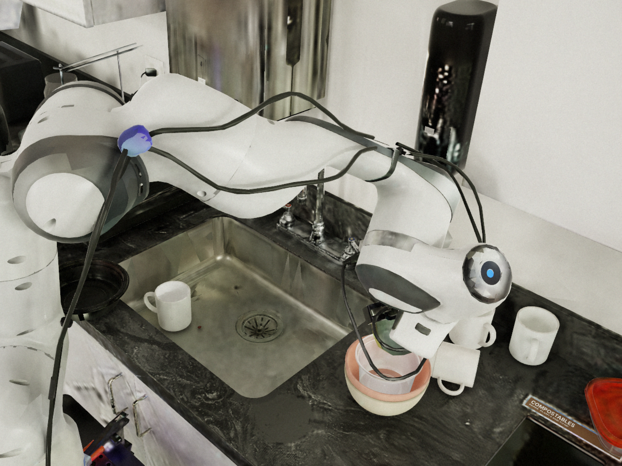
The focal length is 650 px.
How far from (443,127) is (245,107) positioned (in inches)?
22.22

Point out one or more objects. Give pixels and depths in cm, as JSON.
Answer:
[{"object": "sink basket strainer", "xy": [257, 330], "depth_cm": 154.6}, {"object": "tap spout", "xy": [319, 188], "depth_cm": 147.7}, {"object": "white upright mug", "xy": [538, 336], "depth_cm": 121.3}]

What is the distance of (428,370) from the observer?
1.12 meters

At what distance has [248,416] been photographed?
44.30 inches

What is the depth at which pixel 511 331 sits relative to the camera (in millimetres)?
1343

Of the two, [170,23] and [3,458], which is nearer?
[3,458]

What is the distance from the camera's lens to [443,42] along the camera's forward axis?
3.515 feet

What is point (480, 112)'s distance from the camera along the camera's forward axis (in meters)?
0.84

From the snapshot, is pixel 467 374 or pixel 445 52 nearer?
pixel 445 52

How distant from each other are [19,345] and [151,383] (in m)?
0.45

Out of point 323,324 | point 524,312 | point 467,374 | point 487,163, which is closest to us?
point 487,163

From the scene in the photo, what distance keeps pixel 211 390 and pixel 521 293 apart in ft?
2.08

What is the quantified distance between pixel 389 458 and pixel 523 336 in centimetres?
36.3

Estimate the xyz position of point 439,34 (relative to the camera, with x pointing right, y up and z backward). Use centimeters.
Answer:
(21.2, 32.8, -107.1)

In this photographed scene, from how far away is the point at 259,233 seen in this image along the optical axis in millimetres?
1605

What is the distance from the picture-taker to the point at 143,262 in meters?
1.54

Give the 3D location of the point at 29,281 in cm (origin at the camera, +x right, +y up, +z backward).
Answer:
(-29.7, -5.1, -68.5)

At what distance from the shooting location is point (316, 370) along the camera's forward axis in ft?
4.02
